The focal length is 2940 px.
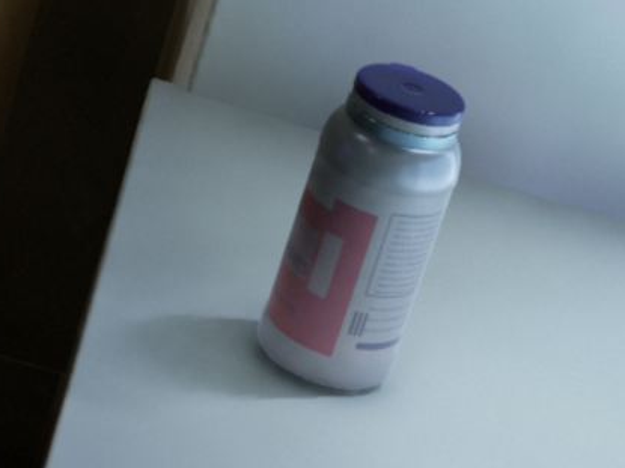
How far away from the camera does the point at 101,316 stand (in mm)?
1009

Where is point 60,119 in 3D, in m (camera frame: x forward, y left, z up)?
(2.261, 0.194, 0.088)

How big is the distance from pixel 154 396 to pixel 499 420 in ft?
0.432

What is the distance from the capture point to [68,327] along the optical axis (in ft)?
7.661

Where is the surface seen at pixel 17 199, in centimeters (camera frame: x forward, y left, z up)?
(229.1, 23.0, 2.7)

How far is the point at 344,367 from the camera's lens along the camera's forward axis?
3.296 feet

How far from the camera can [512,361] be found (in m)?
1.073

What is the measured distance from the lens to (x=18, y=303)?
2328mm

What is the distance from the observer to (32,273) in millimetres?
2317

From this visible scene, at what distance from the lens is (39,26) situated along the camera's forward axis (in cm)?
223.0

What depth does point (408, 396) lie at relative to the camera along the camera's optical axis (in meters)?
1.024

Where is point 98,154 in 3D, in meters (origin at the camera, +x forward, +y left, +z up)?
(2.272, 0.165, 0.062)

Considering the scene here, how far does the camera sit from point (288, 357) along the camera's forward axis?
3.305ft

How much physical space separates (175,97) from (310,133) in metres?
0.058
